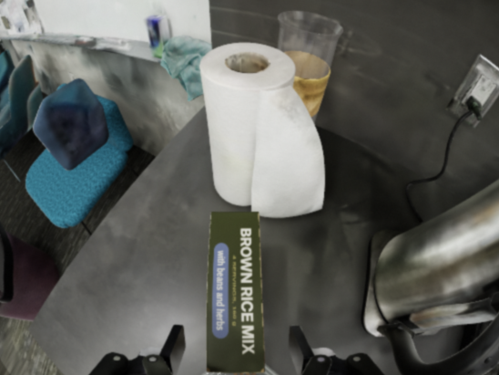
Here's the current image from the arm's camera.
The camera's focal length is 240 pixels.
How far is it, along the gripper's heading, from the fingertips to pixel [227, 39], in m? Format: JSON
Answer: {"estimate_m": 0.222}
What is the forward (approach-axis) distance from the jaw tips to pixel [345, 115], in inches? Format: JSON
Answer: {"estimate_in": 9.1}
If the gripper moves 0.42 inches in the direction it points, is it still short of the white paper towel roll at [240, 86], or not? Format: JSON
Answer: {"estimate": true}
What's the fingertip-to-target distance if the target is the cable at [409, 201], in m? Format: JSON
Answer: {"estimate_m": 0.371}
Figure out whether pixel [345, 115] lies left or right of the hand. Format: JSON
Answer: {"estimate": "right"}
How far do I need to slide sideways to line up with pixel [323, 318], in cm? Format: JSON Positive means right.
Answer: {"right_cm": 11.3}
